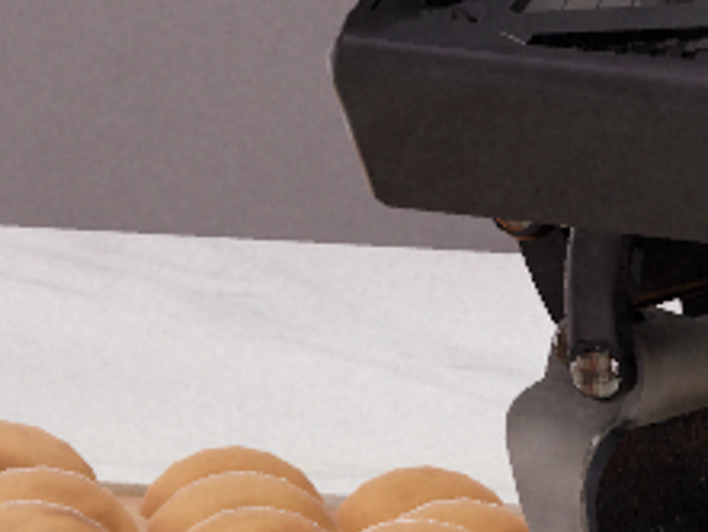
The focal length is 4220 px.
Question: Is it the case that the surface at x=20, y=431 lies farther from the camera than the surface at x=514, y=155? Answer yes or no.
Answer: Yes.

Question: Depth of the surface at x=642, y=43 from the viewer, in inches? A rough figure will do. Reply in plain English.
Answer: Looks like 21 inches.

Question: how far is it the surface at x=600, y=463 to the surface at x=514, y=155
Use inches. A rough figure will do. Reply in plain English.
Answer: Just about 4 inches.

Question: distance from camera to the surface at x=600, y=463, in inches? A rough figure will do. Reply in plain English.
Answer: The camera is 25 inches from the surface at x=600, y=463.

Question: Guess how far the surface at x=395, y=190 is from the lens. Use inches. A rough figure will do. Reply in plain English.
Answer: That's 22 inches.

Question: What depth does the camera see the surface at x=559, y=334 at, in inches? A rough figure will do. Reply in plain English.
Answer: Maybe 26 inches.

